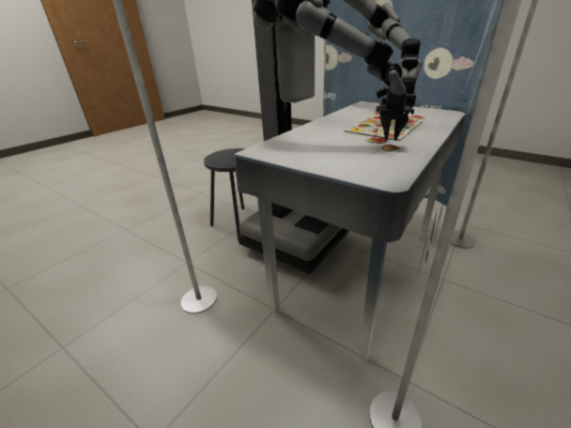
Operator: how much further back is point (211, 311) compared to point (113, 390)
Robot: 0.27 m
Operator: how much further back is point (179, 252) compared to point (298, 76)
Robot: 0.54 m
Operator: how much further back is point (202, 313) compared to point (400, 216)
Robot: 0.63 m
Operator: Q: distance between point (400, 216) and point (290, 1)?
Robot: 0.64 m
Operator: Now find how far point (298, 76) is from point (211, 311).
Robot: 1.08 m
Operator: Depth estimate for point (290, 1), please.
Robot: 0.79 m
Operator: Estimate the true distance between point (113, 390) and point (179, 252).
Robot: 0.76 m
